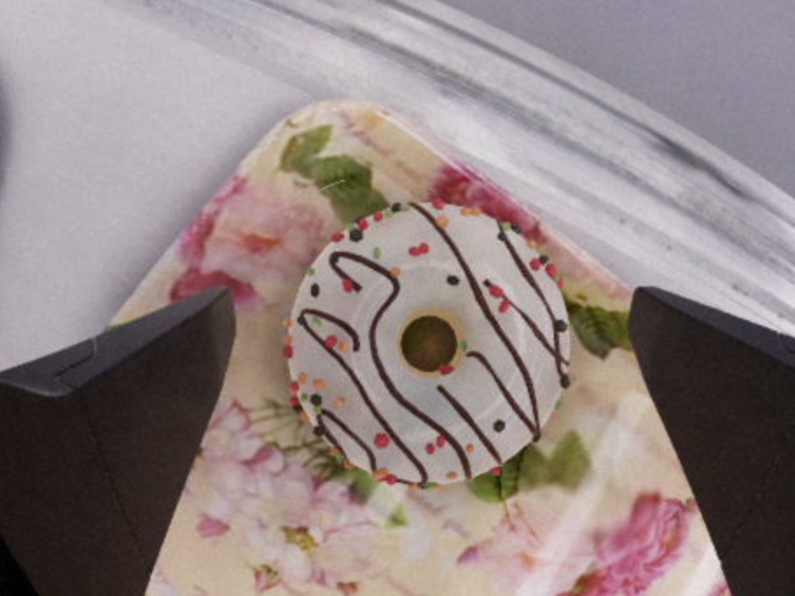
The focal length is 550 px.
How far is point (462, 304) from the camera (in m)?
0.121
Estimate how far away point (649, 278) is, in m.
0.149
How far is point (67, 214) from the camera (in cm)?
16.2
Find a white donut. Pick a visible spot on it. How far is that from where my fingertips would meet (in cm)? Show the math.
Where the fingertips would meet: pixel (437, 316), depth: about 10.8 cm
White donut: pixel (369, 380), depth: about 11.5 cm
Ahead = object depth - fingertip depth = 11.5 - 10.8 = 0.7 cm
Right of the fingertips: about -1.3 cm
Down from the fingertips: about 1.5 cm
Total distance = sqrt(ahead^2 + right^2 + down^2) = sqrt(0.7^2 + (-1.3)^2 + 1.5^2) = 2.1 cm
